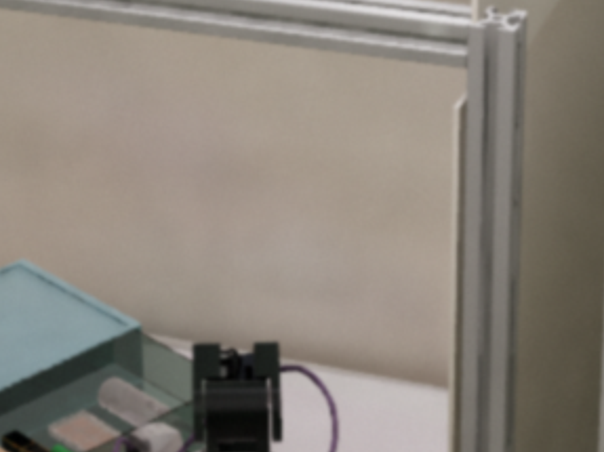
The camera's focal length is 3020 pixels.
> How do the spot at <390, 19> and the clear plastic bottle seen at <127, 396> compare, which is closer to the camera?
The spot at <390, 19> sits closer.
> Of the two, the spot at <236, 379> and the spot at <358, 171>, which is closest to the camera?
The spot at <236, 379> is nearer.
> What depth does the camera see the spot at <455, 324> at?
About 260 centimetres.
> I'd like the distance from the camera to the spot at <62, 188>.
Looks like 395 centimetres.
> What's the depth of the spot at <78, 274> in this frame?
Somewhere near 400 centimetres.
